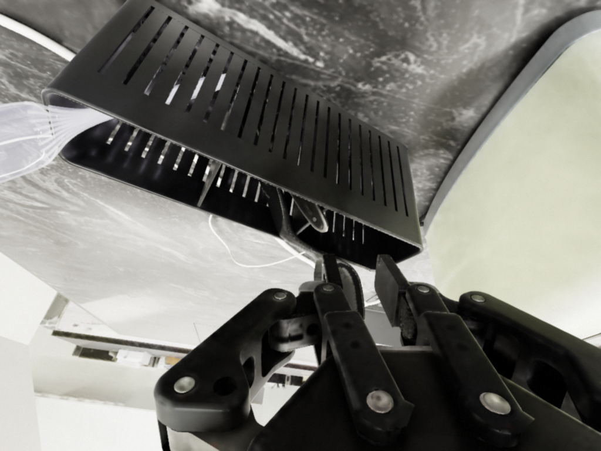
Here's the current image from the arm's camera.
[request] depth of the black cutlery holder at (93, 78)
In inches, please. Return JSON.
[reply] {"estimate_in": 6.1}
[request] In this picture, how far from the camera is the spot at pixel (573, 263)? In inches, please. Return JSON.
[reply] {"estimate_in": 6.6}
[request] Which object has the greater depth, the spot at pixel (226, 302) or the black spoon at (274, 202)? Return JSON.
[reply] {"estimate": "spot at pixel (226, 302)"}
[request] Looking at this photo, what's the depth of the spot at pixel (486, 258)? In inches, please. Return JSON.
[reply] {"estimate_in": 9.4}
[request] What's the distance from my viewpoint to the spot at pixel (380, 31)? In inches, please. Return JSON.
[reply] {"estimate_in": 8.3}
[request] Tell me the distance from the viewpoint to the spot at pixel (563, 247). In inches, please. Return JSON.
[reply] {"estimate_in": 6.8}
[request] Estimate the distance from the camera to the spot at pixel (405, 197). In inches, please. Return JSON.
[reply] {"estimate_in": 9.9}
